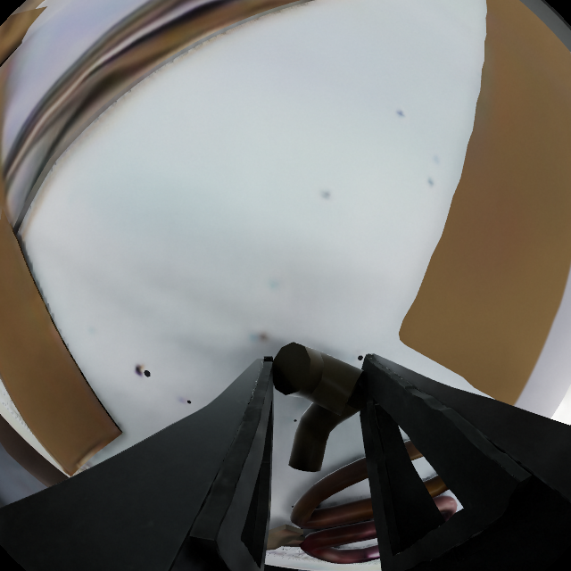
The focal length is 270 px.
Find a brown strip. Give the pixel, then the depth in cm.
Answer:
(82,434), 10.4 cm

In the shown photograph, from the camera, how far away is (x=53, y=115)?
78mm

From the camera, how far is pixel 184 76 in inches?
3.40

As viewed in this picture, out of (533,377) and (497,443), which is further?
(533,377)

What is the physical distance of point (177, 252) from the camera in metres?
0.096

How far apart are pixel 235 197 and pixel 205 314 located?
4.6 cm

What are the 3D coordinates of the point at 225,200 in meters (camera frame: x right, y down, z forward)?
(-0.022, -0.032, 0.094)

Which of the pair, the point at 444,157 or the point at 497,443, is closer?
the point at 497,443

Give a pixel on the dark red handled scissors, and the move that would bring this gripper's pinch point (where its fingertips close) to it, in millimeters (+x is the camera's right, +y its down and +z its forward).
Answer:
[324, 519], offset (10, 95, 19)

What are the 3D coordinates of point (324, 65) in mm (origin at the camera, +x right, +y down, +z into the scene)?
(17, -95, 86)

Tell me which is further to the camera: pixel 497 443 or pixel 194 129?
pixel 194 129

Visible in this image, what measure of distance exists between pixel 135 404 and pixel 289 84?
0.158 metres

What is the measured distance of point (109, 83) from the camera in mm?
80

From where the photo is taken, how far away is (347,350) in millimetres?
100

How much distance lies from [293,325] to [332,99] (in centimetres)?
9.2

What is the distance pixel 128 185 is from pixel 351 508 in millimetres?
189

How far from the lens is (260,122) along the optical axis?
90mm

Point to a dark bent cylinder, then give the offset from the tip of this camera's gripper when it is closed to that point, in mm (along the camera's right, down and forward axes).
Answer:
(308,381), offset (-4, -3, -15)

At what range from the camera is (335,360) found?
0.243 feet

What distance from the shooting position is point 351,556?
11.0 centimetres
